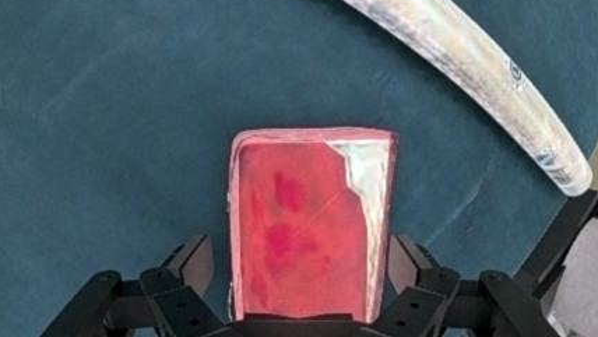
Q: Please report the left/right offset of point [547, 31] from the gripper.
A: 21.2 centimetres to the right
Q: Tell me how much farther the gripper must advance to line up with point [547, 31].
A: 7.6 centimetres
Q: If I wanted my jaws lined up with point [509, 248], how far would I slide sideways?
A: 17.5 centimetres to the right
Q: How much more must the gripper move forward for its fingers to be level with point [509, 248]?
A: 6.7 centimetres
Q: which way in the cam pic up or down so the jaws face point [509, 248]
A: down
